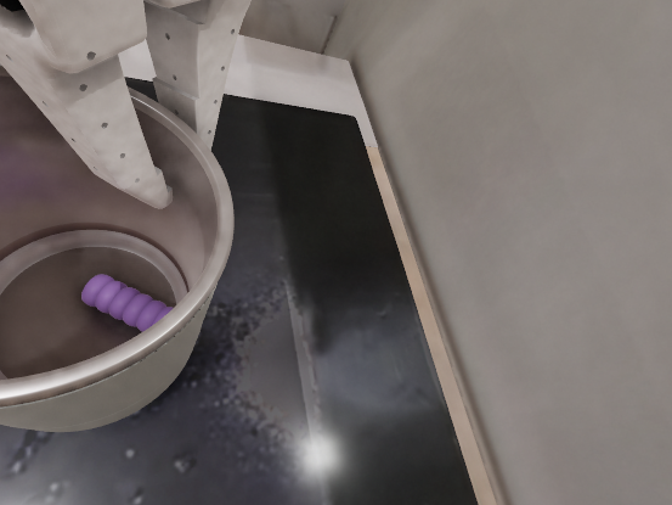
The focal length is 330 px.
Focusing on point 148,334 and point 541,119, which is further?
point 541,119

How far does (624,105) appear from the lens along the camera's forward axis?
169 millimetres

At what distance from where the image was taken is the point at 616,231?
0.562 ft

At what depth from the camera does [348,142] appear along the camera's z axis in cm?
32.7

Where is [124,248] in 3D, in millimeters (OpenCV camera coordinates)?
(-104, -2, 150)

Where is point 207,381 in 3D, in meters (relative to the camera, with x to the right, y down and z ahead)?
(-0.076, 0.075, 0.181)

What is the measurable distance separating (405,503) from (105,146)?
0.785 ft

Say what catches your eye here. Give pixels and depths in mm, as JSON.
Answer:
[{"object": "purple pen grip", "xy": [137, 304], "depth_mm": 126}]

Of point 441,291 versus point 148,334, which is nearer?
point 148,334

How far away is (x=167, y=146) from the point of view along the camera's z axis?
0.10 metres

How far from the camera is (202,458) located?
6.47 inches

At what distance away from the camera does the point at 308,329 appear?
0.730 feet

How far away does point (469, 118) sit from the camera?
24.6cm

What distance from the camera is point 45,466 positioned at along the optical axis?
13.7 centimetres

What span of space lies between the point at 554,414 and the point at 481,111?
195mm

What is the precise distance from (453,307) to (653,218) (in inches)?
4.94

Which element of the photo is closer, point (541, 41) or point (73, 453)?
point (73, 453)

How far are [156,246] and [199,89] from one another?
0.09 m
